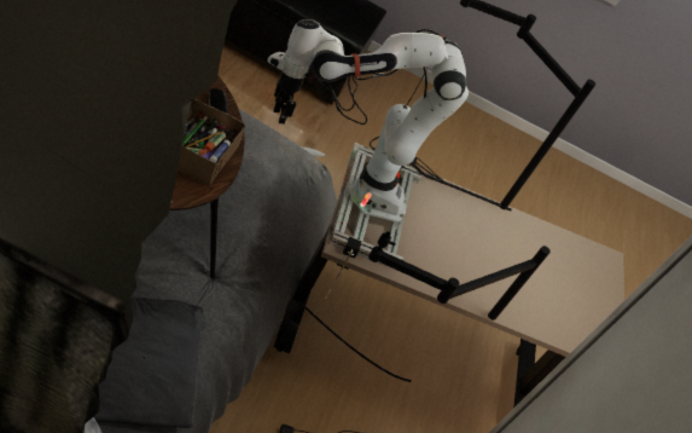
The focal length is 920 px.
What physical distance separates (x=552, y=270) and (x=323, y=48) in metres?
1.367

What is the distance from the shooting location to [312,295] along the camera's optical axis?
4.071 metres

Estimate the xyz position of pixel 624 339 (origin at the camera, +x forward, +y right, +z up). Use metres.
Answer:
(2.437, 0.738, -0.324)

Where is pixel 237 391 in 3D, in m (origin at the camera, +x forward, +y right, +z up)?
(3.464, -0.409, -0.657)

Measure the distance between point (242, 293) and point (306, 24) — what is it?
107.9 centimetres

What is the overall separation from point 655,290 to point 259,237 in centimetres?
165.1

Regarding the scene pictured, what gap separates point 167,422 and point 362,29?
2.511 metres

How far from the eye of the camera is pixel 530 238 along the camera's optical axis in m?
3.661

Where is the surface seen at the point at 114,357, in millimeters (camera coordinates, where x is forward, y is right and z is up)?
(2987, -753, -457)

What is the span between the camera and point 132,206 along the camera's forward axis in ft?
4.432

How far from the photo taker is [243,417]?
11.735 feet

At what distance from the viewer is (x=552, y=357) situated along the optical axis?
378.8cm

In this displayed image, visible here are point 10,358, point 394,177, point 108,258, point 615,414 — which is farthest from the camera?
point 394,177

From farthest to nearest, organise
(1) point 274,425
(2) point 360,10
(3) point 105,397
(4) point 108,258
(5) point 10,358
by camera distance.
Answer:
(2) point 360,10
(1) point 274,425
(3) point 105,397
(5) point 10,358
(4) point 108,258

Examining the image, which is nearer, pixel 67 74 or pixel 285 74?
pixel 67 74

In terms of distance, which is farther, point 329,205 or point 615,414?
point 329,205

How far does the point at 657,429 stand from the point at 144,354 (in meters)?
1.700

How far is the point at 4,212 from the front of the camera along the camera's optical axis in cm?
149.1

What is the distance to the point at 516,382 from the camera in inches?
159.11

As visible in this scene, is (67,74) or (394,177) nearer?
(67,74)

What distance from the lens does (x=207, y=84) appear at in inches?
44.14

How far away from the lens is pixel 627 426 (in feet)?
6.973

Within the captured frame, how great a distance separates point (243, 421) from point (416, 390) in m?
0.799
